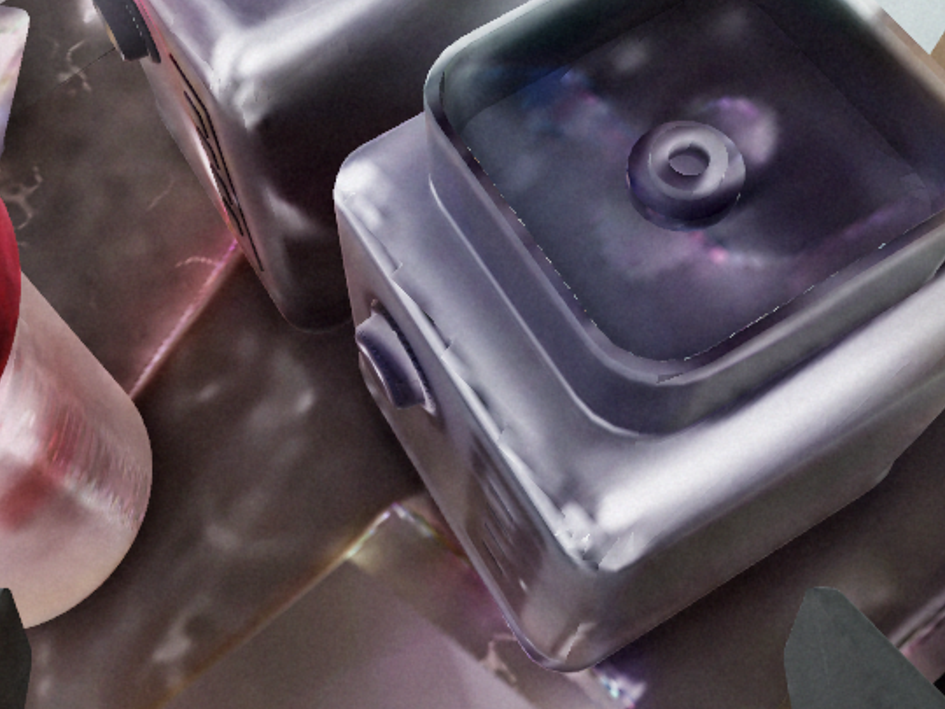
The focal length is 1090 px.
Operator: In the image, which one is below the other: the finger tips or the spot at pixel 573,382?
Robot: The finger tips.
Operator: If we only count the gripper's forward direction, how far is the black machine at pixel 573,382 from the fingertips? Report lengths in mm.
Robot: 150 millimeters.
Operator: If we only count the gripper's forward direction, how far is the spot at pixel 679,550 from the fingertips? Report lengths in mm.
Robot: 141 millimeters.
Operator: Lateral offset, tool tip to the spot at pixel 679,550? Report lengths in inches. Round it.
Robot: 3 inches to the right.
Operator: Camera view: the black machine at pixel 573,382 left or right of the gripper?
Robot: Right.
